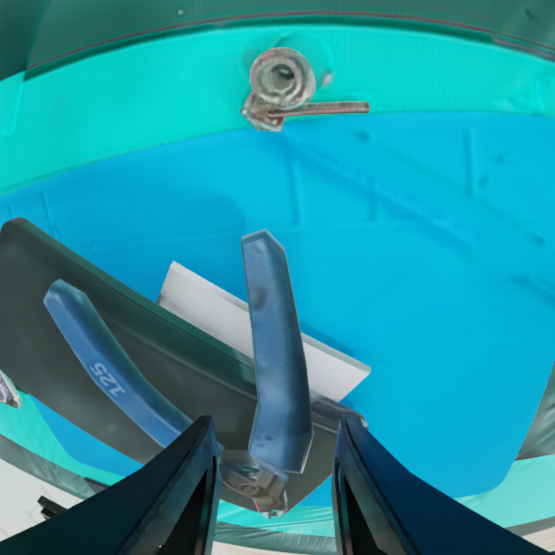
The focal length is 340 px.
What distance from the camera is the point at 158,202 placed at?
106 millimetres

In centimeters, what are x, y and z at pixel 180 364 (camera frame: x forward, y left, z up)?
(10.4, 3.1, -2.8)

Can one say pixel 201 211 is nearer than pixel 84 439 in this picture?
Yes

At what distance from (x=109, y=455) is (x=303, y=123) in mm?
221

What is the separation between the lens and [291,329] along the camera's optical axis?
8.7 cm

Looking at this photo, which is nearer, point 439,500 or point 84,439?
point 439,500

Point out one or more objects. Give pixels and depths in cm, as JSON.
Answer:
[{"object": "small brown metal fitting", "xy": [279, 83], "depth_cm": 8.0}, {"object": "blue handled cutters", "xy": [273, 315], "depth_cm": 8.5}, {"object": "silver battery", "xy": [223, 310], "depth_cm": 10.1}]

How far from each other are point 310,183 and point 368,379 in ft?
0.24

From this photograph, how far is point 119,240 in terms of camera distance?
0.11 m

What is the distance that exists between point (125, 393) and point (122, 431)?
0.04m

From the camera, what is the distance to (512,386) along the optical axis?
112 mm

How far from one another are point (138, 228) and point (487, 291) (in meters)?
0.12

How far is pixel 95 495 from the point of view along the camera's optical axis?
0.149ft

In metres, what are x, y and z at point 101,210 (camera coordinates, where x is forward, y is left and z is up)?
(0.111, 0.064, 0.024)

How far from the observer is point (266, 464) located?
10.8 cm

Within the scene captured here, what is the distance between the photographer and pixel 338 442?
84 millimetres

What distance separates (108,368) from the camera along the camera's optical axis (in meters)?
0.09
